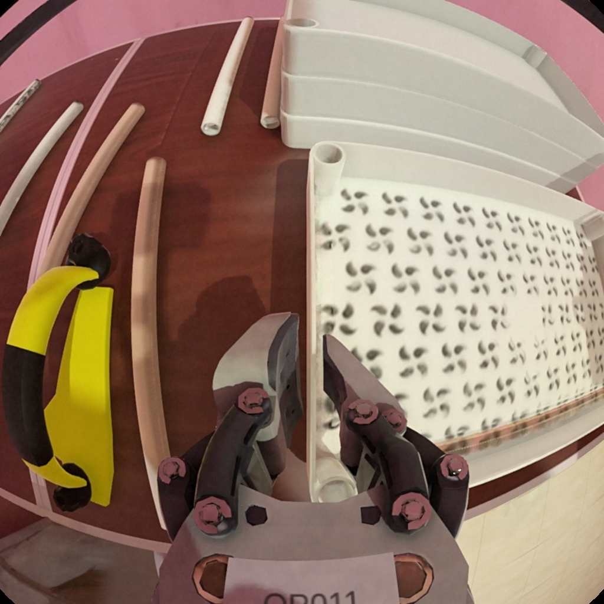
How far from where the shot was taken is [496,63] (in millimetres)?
164

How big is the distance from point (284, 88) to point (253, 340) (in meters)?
0.15

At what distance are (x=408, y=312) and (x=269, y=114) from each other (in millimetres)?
172

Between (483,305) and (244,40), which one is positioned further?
(244,40)

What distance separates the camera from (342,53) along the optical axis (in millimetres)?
114

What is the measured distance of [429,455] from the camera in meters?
0.07

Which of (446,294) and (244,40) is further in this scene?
(244,40)

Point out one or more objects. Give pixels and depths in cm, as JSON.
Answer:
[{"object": "white tray", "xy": [441, 35], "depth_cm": 16.5}]

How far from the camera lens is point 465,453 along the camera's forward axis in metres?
0.13

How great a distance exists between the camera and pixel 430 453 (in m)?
0.07

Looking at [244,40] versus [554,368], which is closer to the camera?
[554,368]

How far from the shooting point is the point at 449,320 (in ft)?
0.49

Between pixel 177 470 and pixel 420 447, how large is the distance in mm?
73

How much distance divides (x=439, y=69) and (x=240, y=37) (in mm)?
240

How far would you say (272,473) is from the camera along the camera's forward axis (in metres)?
0.09

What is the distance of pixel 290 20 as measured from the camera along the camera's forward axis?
0.10 meters

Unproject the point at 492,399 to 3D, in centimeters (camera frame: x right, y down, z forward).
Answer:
(11.4, 5.9, 14.0)

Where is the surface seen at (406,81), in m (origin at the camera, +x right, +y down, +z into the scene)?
(0.063, -0.132, 0.129)
